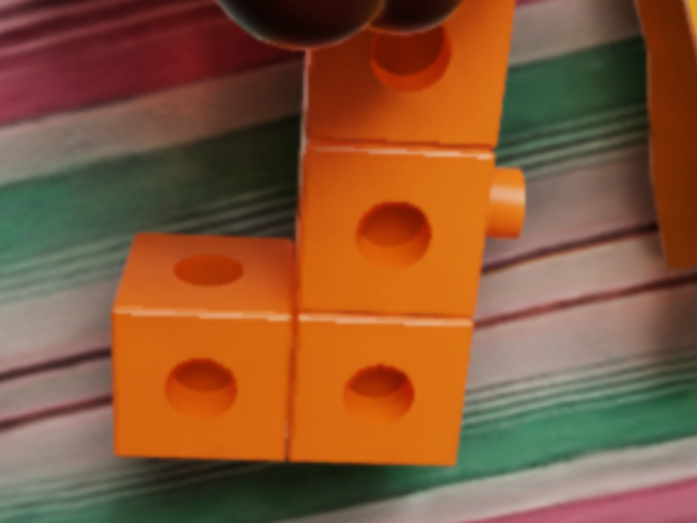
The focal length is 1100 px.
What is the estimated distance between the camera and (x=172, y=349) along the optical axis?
124 mm

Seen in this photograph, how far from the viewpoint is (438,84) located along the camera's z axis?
0.365ft

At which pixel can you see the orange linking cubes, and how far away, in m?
(387, 213), 0.124 m

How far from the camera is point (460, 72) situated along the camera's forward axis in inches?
4.36

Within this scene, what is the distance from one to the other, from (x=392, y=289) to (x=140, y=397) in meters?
0.032

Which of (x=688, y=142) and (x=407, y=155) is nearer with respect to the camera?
(x=407, y=155)

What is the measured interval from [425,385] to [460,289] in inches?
0.51

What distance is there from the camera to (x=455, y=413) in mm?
129

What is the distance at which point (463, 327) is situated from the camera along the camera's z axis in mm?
124

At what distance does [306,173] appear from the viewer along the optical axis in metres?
0.115

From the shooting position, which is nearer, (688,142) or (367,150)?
(367,150)

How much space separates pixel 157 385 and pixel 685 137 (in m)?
0.070

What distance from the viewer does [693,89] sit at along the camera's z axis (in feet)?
0.433

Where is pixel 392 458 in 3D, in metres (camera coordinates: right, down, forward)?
(0.005, 0.023, 0.132)

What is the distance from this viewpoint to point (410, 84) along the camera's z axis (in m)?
0.113

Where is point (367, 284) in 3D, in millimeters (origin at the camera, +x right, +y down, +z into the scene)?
(2, 2, 121)
